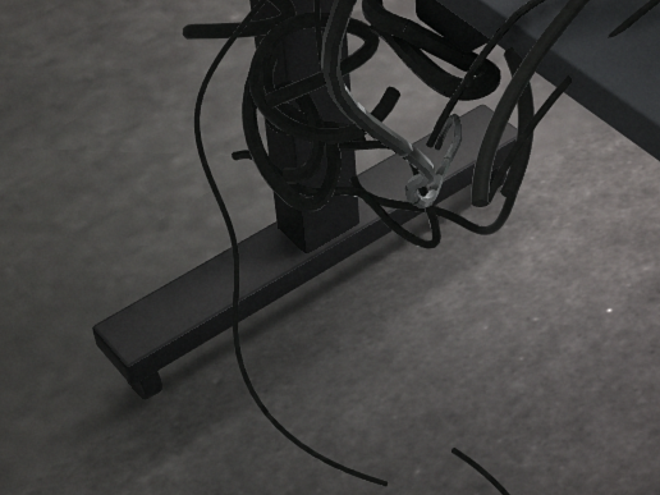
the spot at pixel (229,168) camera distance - 2.0 metres
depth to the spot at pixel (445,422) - 1.7 metres
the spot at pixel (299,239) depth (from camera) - 1.7 metres
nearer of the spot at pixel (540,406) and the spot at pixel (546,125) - The spot at pixel (540,406)
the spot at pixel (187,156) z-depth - 2.0 metres
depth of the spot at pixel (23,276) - 1.9 metres
